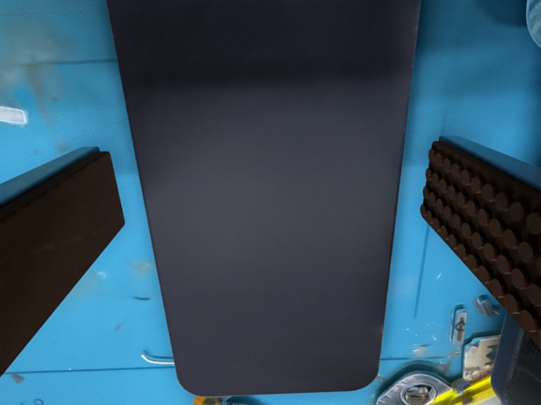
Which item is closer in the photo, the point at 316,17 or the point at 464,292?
the point at 316,17

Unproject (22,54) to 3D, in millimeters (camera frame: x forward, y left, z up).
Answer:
(96, 67, 40)

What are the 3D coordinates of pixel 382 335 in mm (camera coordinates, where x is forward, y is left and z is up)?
(121, -38, -45)

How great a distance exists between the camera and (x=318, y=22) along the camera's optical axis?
8.4cm

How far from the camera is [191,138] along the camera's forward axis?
0.094m

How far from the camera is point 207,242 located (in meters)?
0.106

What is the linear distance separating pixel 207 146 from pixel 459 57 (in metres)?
0.072

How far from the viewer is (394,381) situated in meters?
0.147

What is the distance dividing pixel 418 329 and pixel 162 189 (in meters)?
0.107

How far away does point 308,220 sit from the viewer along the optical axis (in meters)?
0.104

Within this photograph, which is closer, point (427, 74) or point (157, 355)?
point (427, 74)

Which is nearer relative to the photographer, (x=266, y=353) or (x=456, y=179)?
(x=456, y=179)

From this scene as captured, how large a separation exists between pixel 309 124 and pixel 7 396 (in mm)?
167

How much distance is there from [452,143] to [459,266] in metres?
0.062

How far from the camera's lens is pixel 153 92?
89mm

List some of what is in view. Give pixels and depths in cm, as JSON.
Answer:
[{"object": "grey thin strip", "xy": [461, 322], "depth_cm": 13.1}, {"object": "whitish flat strip", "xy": [14, 115], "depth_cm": 10.3}]

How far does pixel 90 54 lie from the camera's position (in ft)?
0.316

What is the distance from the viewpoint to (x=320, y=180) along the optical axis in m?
0.099
